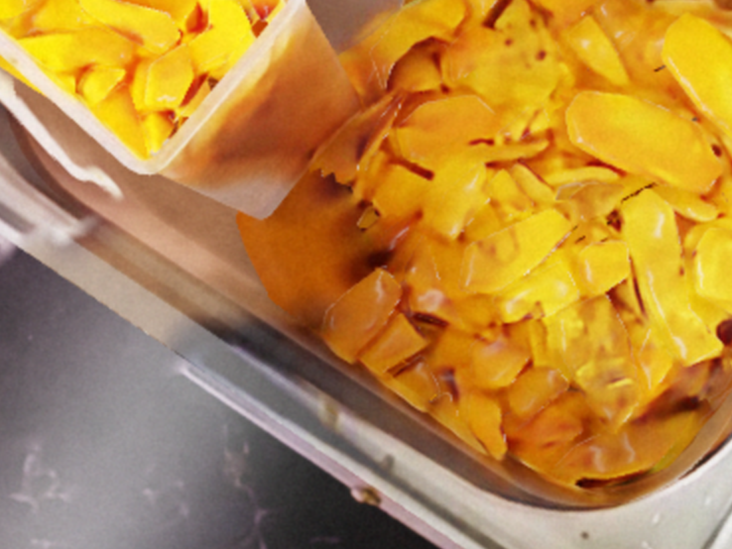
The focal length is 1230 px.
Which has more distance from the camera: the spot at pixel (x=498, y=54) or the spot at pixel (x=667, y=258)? the spot at pixel (x=498, y=54)
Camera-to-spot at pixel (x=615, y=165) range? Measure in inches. 25.8 in
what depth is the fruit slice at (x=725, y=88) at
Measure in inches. 26.2 in
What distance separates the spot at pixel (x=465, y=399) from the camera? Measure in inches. 26.2 in
